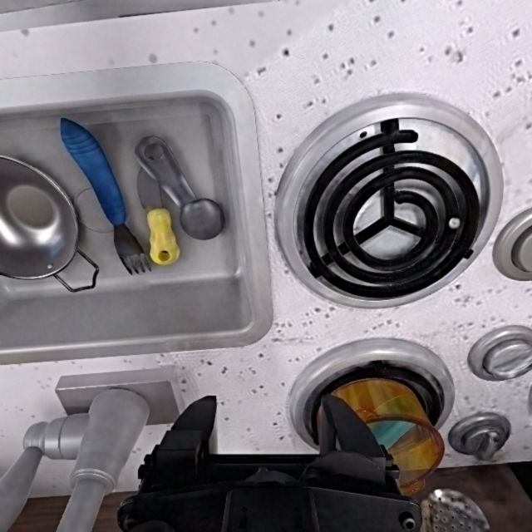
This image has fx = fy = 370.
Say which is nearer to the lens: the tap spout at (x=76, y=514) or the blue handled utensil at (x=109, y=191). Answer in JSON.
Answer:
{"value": "tap spout"}
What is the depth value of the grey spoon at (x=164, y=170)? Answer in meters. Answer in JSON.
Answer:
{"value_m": 0.273}
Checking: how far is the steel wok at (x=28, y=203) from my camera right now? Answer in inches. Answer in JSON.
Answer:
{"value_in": 11.4}
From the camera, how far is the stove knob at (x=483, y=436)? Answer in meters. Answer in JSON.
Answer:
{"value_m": 0.321}
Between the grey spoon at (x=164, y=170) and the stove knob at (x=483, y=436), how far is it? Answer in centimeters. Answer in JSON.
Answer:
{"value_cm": 34.4}
